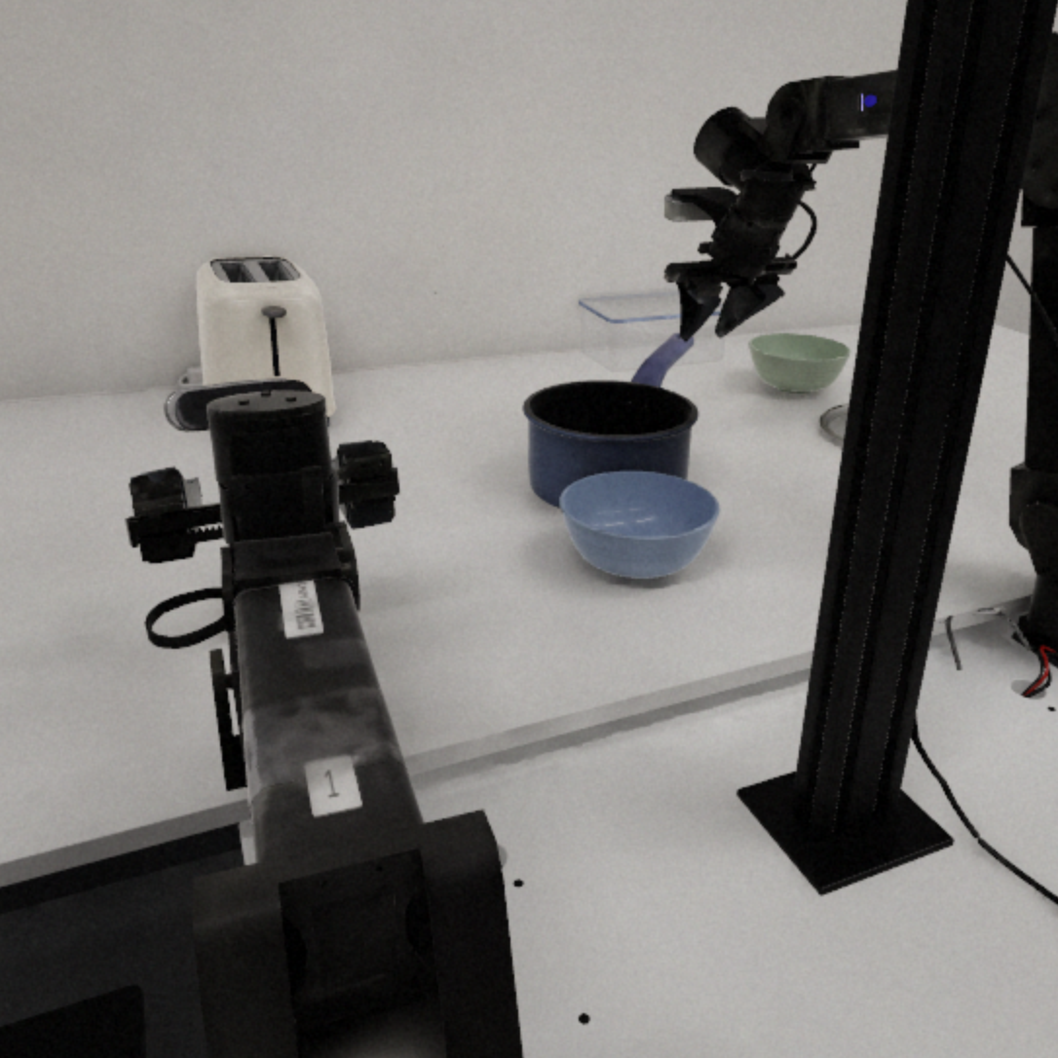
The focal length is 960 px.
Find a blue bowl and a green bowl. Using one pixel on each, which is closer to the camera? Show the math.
Blue bowl: pixel (599, 517), depth ≈ 86.0 cm
Green bowl: pixel (780, 361), depth ≈ 123.4 cm
Comparison: 86.0 < 123.4
Answer: blue bowl
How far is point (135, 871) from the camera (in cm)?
143.8
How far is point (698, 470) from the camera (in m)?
1.027
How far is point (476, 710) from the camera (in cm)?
63.6
